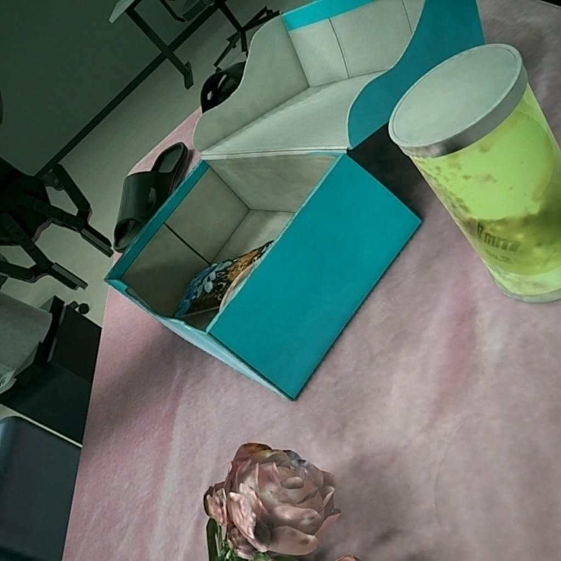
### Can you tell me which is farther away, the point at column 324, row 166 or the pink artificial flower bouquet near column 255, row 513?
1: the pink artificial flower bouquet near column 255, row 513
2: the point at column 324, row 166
2

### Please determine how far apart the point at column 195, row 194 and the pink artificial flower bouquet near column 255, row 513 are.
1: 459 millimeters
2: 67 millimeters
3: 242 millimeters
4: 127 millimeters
1

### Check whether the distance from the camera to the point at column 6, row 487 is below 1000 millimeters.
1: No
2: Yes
2

